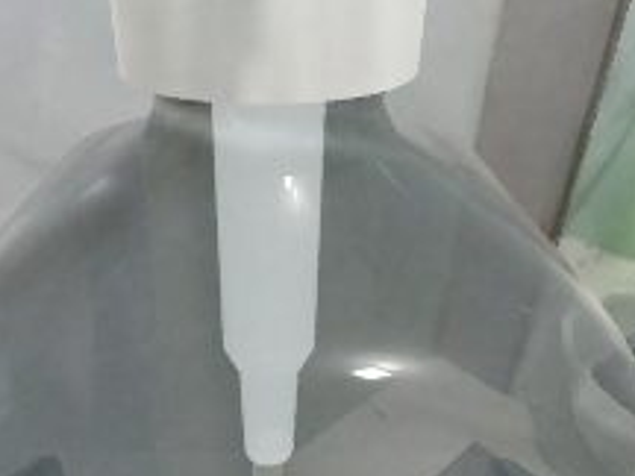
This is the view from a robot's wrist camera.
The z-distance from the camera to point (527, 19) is 42.3 centimeters.
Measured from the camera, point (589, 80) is 40.9 centimeters away.
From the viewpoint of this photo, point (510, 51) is 43.8 centimeters away.
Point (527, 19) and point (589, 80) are 5.9 centimeters apart.
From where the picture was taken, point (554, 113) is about 43.0 centimeters away.
